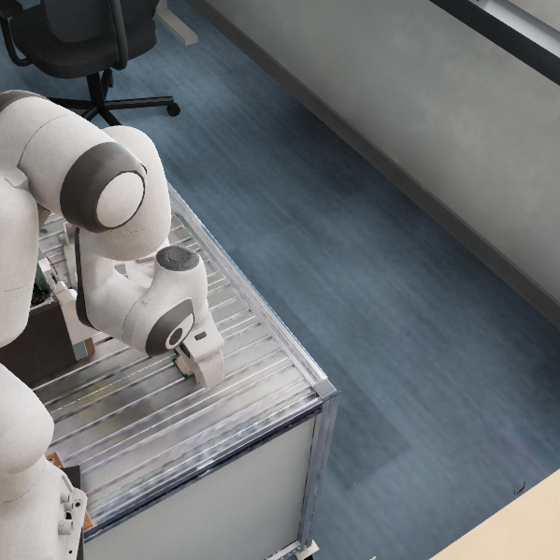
Query: Which sits closer to the camera, the spot at pixel <120, 558> or the spot at pixel <450, 54>, in this frame? Answer in JSON.
Result: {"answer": "spot at pixel <120, 558>"}
Query: Is the spot at pixel <54, 33> in excess of 2 metres from the lens? Answer in JSON.
Result: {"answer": true}
Query: Quick one: the spot at pixel <377, 548> or the spot at pixel <306, 155>, which is farther out from the camera? Answer in JSON.
Result: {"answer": "spot at pixel <306, 155>"}
Query: Report the depth value at the spot at pixel <524, 365>. Use metres. Answer in JSON.
Result: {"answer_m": 2.41}
Query: how far away is the spot at pixel <466, 213> from the camera in this shot
Use metres. Answer in JSON.
Result: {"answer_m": 2.70}
Query: What's the as-the-crow-flies distance from the spot at pixel <120, 558> to the spot at pixel <54, 33> in metres? Answer in JSON.
Result: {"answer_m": 1.81}
